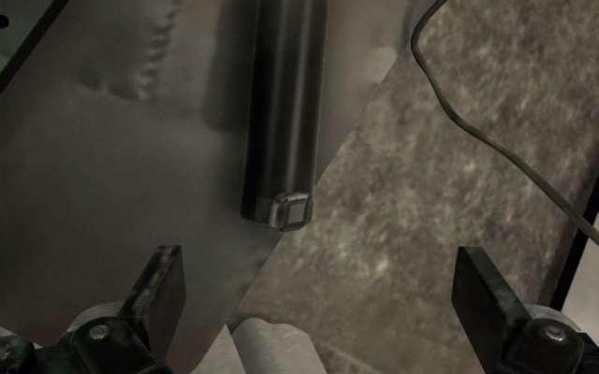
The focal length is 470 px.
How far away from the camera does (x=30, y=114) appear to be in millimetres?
242

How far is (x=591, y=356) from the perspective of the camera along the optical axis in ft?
0.341

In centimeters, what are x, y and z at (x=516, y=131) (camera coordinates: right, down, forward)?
(58.6, -15.1, 126.6)

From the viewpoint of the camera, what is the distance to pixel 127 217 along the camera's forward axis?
25.8cm

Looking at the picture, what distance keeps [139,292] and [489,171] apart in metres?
1.256

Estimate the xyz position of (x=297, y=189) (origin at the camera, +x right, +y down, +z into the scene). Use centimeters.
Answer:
(-0.1, 0.1, 24.2)

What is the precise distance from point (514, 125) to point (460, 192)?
242mm

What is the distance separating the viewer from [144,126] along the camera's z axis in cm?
25.7

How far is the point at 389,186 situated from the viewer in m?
1.172

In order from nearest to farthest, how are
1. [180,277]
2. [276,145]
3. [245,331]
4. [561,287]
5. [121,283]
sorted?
[180,277] → [276,145] → [121,283] → [245,331] → [561,287]

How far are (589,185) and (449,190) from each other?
1.492 ft

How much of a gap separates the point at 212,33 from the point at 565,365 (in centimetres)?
23.3

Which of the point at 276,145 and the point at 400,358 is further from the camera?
the point at 400,358

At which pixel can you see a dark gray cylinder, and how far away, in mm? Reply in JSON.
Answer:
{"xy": [285, 125], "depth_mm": 238}

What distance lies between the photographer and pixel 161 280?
0.418 ft

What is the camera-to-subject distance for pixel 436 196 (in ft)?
3.967

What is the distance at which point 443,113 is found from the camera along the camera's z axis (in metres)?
1.204

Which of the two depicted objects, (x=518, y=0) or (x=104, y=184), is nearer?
(x=104, y=184)
